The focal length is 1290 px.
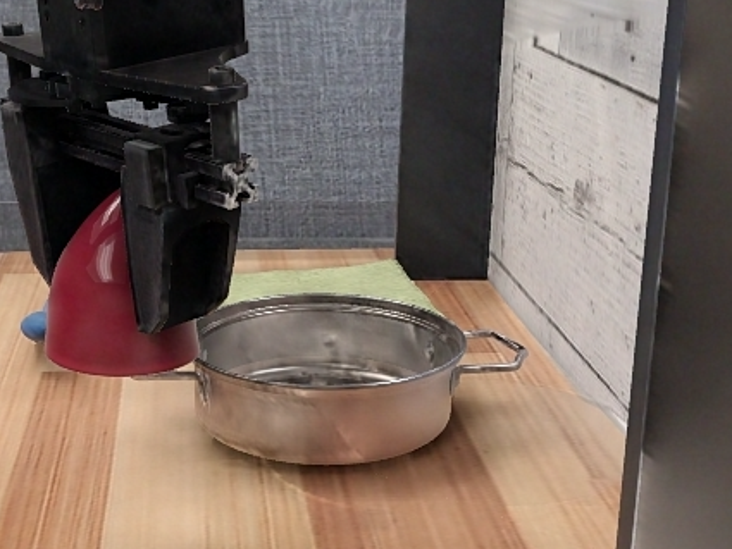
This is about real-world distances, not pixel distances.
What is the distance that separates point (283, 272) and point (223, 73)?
0.312m

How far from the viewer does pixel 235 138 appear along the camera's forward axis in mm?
295

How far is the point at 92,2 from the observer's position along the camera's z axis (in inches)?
11.03

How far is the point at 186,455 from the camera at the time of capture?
16.45 inches

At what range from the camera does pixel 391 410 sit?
408 mm

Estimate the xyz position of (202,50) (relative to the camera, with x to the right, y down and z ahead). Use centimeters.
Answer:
(-4.1, -5.6, 32.6)

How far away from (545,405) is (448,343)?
0.152 feet

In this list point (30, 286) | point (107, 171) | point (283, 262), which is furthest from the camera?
point (283, 262)

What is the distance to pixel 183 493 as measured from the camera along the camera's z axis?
391 millimetres

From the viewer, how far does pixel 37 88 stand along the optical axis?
0.335 meters

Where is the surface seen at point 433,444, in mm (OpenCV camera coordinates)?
(22, 57, 432)

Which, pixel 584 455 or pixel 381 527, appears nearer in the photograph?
pixel 381 527

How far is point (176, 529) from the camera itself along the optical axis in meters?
0.369

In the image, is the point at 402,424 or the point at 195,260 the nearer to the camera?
the point at 195,260

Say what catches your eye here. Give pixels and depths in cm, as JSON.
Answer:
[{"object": "silver pot", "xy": [252, 353], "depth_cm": 47.9}]

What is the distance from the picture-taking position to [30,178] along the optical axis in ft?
1.116

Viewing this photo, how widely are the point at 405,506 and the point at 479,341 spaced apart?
0.517ft

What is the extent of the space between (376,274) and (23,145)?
275 mm
